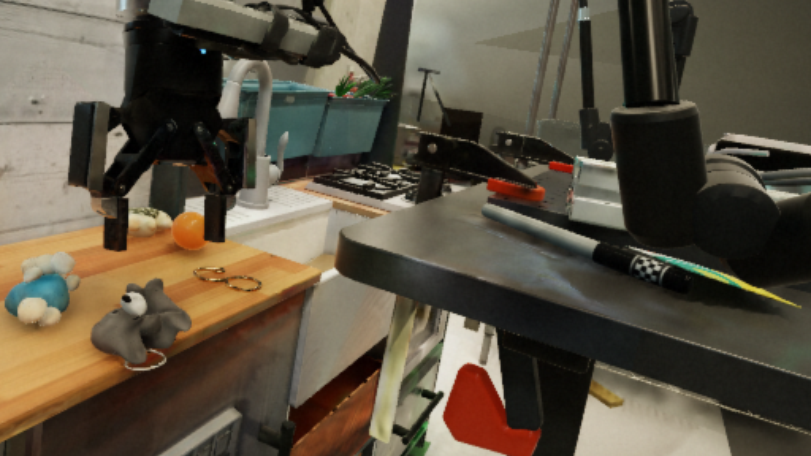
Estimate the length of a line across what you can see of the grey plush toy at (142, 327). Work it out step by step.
Actual size ≈ 5.3 cm
Edge pixels: (119, 356), (168, 297)
Apparent size = √((168 − 119)² + (356 − 297)²) = 77 px
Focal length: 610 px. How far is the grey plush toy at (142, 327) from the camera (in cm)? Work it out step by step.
Depth = focal length × actual size / apparent size = 610 × 5.3 / 77 = 42.0 cm
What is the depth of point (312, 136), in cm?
109.0
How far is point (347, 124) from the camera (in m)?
1.193
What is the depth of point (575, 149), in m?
1.704
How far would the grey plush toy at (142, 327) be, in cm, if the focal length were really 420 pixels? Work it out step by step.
Depth = focal length × actual size / apparent size = 420 × 5.3 / 77 = 28.9 cm
